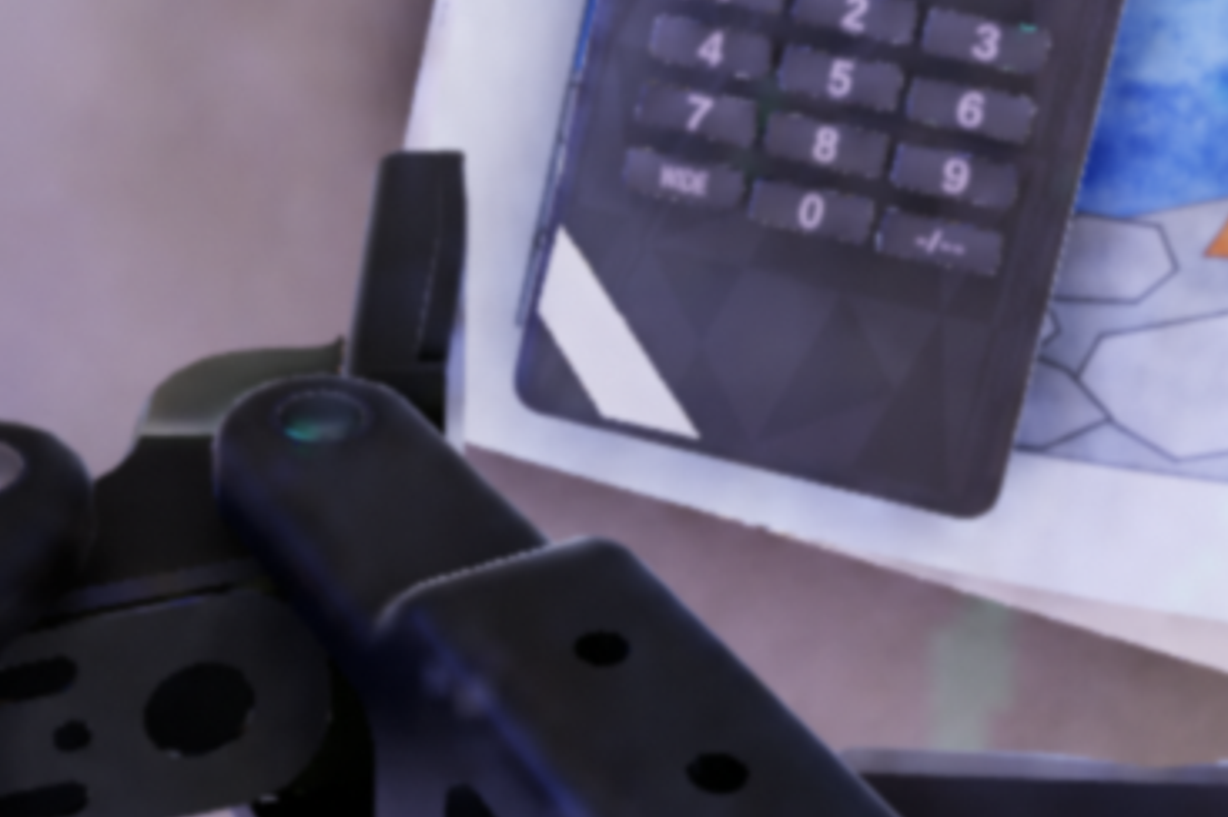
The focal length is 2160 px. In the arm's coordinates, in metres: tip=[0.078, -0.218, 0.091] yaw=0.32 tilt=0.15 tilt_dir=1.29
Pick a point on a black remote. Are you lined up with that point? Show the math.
Black remote: at (794, 185)
Going straight down, the gripper lands at: (738, 41)
Offset right in the image ≈ 0.006 m
Offset up in the image ≈ -0.015 m
Image right, in the arm's axes = (cos(yaw), sin(yaw)) = (cos(0.32), sin(0.32)) = (0.949, 0.315)
Image up, in the arm's axes = (-sin(yaw), cos(yaw)) = (-0.315, 0.949)
Move = offset right × image right + offset up × image up = 0.006 × (0.949, 0.315) + (-0.015) × (-0.315, 0.949) = (0.010, -0.012) m
Goal = tip + move = (0.078, -0.218) + (0.010, -0.012) = (0.088, -0.230) m
Distance to move = √(0.010² + (-0.012)²) = 0.016 m
Lined up (within 0.02 m)? 0.016 < 0.02, so yes
